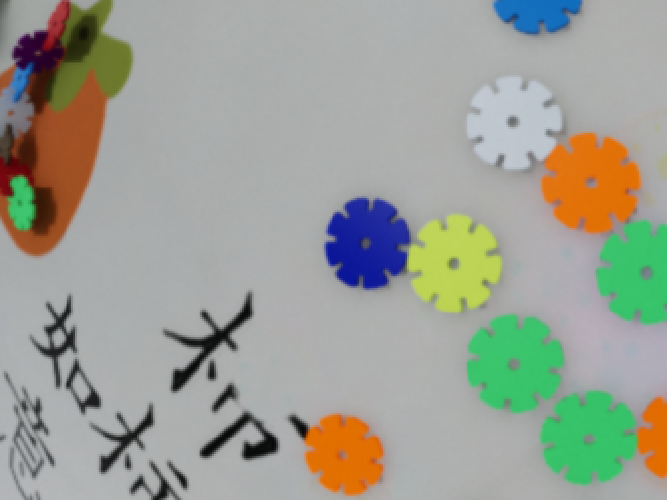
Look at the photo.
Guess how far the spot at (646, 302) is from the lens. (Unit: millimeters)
147mm
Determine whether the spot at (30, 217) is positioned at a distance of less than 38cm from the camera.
yes
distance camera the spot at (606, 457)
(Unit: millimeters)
149mm
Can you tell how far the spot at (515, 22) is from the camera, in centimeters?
17cm
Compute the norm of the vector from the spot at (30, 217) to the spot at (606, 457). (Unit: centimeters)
31cm
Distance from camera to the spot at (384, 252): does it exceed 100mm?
yes
